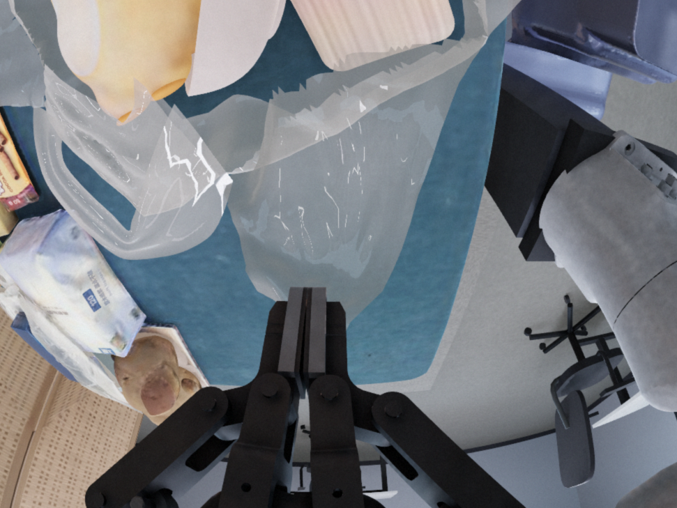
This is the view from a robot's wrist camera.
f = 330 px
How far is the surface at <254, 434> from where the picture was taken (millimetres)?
Maybe 80 millimetres.

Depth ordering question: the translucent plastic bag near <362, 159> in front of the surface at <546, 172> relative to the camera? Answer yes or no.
yes

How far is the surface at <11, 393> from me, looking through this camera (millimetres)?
I'd estimate 564 millimetres.

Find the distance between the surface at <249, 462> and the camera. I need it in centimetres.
Approximately 7.0 centimetres.

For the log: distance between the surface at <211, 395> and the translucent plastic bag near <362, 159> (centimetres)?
12.9 centimetres

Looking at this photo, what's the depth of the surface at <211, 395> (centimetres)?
Approximately 8.8 centimetres.

